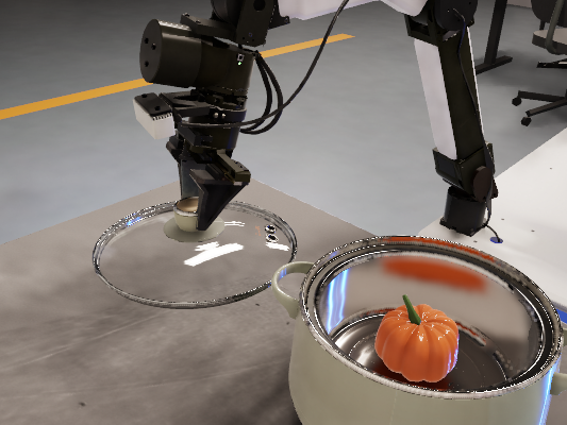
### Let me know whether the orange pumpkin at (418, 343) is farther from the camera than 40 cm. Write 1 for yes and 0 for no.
1

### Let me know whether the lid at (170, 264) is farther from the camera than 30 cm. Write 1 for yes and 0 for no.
1

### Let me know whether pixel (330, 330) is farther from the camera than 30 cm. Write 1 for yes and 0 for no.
1

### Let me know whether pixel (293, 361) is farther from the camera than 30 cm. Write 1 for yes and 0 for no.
1

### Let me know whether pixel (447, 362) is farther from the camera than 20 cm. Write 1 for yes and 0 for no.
1

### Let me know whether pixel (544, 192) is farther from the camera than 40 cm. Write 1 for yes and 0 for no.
1

